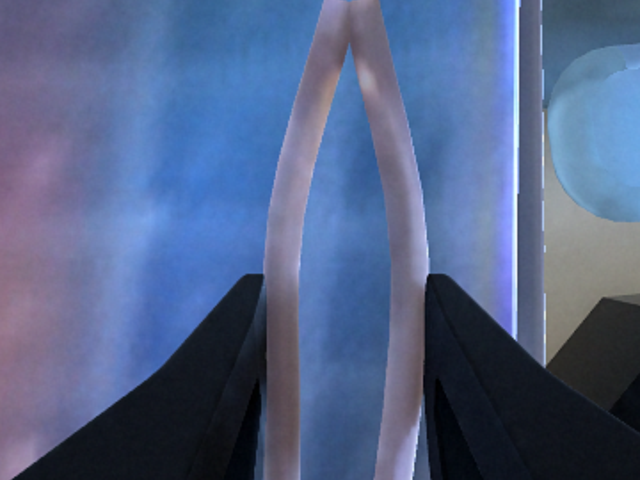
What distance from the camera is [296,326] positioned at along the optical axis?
0.383ft

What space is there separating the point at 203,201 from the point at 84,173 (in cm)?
2.4

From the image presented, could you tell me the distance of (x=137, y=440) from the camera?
0.222 ft

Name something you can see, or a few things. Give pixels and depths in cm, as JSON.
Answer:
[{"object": "tweezers", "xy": [411, 269], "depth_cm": 11.5}]

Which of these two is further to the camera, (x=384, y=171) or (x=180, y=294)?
(x=180, y=294)

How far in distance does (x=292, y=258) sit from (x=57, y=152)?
0.231 feet

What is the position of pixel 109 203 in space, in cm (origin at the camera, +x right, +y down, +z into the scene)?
(-4.2, -0.7, 16.3)

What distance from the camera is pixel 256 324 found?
0.100m

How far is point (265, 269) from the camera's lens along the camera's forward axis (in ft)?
0.382

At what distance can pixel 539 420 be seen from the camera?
0.232 ft

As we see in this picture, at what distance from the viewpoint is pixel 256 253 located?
16.3 centimetres

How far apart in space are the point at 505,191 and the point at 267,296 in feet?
0.219

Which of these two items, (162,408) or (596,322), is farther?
(596,322)

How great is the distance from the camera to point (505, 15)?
0.163 metres

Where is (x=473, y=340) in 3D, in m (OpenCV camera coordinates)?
(0.017, 0.011, 0.088)

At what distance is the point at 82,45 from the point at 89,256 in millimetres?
42

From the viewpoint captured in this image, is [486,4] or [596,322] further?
[596,322]

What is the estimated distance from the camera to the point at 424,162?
163mm
